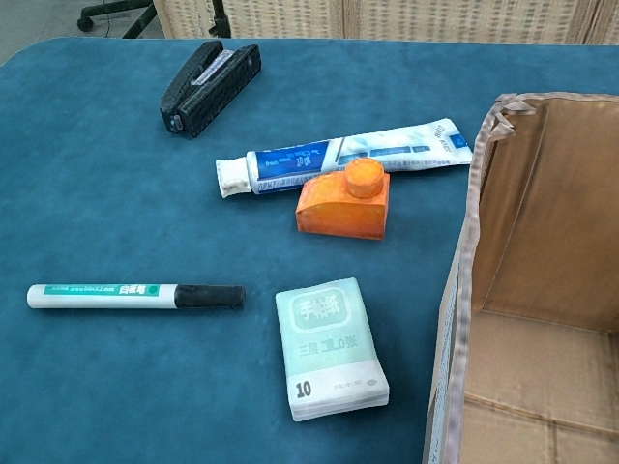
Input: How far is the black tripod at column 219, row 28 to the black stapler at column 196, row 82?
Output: 663 mm
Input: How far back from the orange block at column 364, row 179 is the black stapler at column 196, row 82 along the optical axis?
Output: 143 mm
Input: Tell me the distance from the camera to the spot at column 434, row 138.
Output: 422 mm
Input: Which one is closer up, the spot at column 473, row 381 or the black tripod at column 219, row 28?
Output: the spot at column 473, row 381
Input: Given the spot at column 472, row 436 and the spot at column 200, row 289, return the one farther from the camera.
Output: the spot at column 200, row 289
